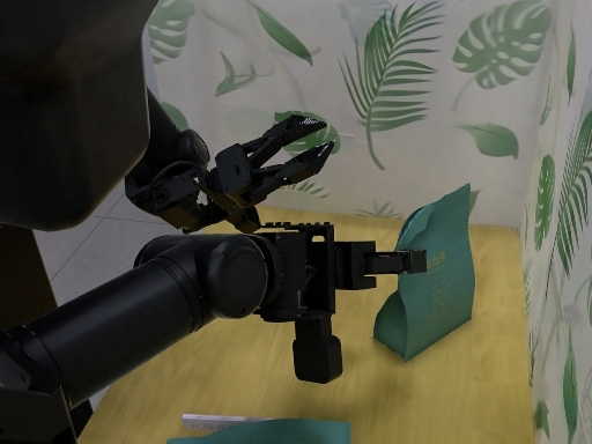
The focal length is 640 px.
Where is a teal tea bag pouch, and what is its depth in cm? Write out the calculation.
Location: (448, 260)
Opposite edges: (412, 358), (458, 188)
Size in pixels = √((458 - 412)² + (358 - 188)²) = 176 px
True size ≈ 25.8 cm
Distance = focal length × true size / size in pixels = 640 × 25.8 / 176 = 93.8 cm
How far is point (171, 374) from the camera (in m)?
0.935
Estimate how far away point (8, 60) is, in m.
0.403
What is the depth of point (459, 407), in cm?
86.5
